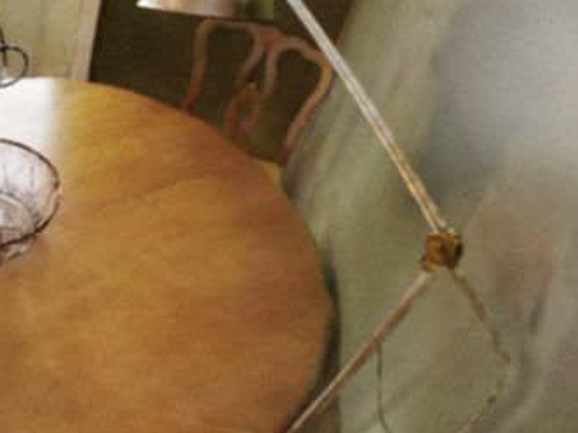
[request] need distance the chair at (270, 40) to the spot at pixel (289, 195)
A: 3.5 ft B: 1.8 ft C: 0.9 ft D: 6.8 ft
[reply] B
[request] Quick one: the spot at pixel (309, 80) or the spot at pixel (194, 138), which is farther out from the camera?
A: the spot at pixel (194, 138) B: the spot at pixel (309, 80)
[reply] B
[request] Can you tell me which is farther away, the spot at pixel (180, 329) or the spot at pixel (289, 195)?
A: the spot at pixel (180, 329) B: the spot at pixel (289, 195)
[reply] B
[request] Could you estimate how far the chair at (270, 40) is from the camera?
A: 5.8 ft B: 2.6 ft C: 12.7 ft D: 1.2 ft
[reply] A
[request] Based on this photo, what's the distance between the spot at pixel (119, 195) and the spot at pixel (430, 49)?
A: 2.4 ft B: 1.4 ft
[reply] A
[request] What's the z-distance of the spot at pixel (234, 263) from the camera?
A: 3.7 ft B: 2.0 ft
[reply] A
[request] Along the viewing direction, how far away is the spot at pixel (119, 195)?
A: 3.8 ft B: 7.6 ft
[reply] A
